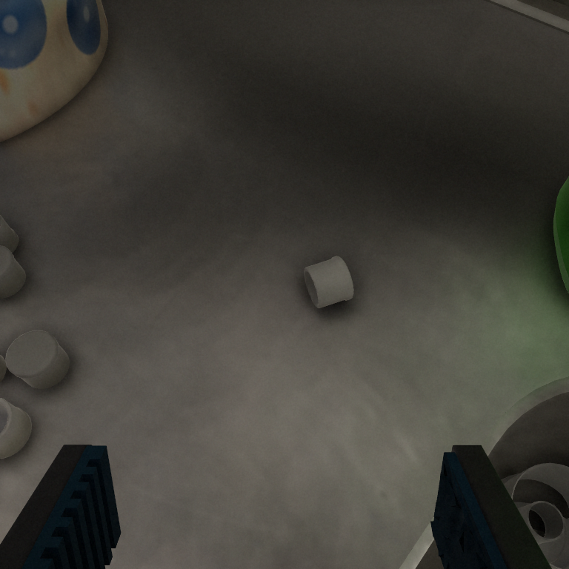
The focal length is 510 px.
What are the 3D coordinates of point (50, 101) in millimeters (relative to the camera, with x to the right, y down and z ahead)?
(-138, -108, 302)

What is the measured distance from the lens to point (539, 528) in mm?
311

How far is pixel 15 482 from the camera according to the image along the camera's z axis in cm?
19.8

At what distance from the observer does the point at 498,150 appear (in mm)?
288

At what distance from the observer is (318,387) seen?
0.216 metres

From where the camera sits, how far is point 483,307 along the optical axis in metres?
0.236

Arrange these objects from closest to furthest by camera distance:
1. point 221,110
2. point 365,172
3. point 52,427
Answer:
1. point 52,427
2. point 365,172
3. point 221,110

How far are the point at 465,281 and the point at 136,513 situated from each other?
174 millimetres

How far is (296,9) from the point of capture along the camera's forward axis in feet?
1.194

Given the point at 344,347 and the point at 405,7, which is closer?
the point at 344,347

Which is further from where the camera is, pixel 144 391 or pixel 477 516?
pixel 144 391

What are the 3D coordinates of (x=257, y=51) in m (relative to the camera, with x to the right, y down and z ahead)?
(-0.018, -0.154, 0.339)

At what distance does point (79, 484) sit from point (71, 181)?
0.222 m

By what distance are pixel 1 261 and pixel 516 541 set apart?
230mm

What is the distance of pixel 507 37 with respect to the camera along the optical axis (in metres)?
0.344

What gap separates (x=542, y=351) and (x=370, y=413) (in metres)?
0.083

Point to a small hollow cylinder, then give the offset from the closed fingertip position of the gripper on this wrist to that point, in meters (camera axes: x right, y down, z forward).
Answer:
[334,271], offset (0.024, -0.049, 0.116)

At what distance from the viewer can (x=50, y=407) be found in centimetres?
21.3
